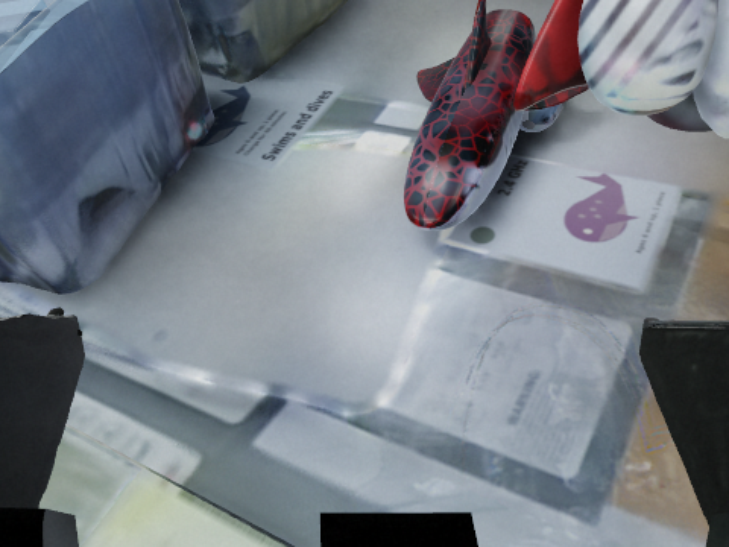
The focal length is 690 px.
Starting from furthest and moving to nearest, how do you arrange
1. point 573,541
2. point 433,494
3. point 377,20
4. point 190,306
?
point 377,20 > point 190,306 > point 433,494 > point 573,541

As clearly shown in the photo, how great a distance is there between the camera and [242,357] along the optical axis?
37.5 centimetres

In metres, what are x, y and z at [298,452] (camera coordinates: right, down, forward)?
(-0.032, 0.085, 0.330)

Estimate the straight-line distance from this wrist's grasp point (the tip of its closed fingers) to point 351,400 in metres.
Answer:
0.252

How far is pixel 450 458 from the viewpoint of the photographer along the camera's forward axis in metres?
0.315

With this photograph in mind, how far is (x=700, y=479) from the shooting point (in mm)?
80

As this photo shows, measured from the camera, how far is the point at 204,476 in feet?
1.084

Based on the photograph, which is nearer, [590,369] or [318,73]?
[590,369]

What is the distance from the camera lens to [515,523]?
29.0 cm

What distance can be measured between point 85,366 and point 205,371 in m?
0.075

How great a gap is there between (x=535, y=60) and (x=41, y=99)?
0.295 meters

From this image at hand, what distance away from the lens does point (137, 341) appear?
396 millimetres

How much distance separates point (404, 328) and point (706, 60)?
22.1 centimetres

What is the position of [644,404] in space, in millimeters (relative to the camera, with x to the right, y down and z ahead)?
(126, 59, 315)

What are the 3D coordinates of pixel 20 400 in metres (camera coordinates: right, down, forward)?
(-0.038, 0.014, 0.076)

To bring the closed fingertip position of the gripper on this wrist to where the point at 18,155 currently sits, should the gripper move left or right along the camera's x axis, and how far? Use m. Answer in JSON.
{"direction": "left", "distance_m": 0.185}

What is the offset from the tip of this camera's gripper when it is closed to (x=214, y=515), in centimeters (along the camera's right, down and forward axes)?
(-6.6, 9.9, 20.9)

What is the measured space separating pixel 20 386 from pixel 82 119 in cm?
36.9

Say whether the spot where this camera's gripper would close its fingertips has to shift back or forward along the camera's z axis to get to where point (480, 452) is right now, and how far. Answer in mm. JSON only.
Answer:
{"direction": "forward", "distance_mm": 216}

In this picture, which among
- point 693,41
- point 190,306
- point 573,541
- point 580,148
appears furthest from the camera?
point 580,148

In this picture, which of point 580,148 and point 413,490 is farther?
point 580,148

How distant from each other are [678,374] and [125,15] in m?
0.422

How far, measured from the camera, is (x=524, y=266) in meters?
0.382

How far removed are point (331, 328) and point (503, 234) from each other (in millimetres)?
113

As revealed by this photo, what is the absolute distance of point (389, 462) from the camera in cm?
31.8

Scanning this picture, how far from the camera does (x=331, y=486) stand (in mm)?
315

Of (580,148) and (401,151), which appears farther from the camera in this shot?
(401,151)
